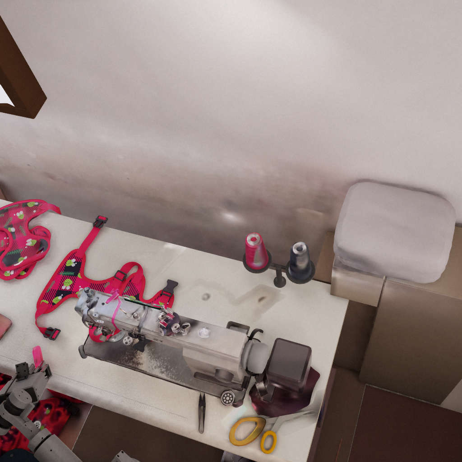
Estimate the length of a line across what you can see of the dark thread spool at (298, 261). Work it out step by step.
Real size ≈ 5.3 cm
Endpoints: (289, 261), (310, 261)
Apparent size = 310 - 289 = 21 px
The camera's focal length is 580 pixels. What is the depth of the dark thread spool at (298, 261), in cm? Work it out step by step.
Distance = focal length · real size / apparent size = 580 · 5.3 / 21 = 146.4 cm
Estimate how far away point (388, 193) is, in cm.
141.2
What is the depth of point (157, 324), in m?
1.404
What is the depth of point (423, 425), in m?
2.131
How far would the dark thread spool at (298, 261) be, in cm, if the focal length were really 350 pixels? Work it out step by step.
Distance = focal length · real size / apparent size = 350 · 5.3 / 21 = 88.3 cm
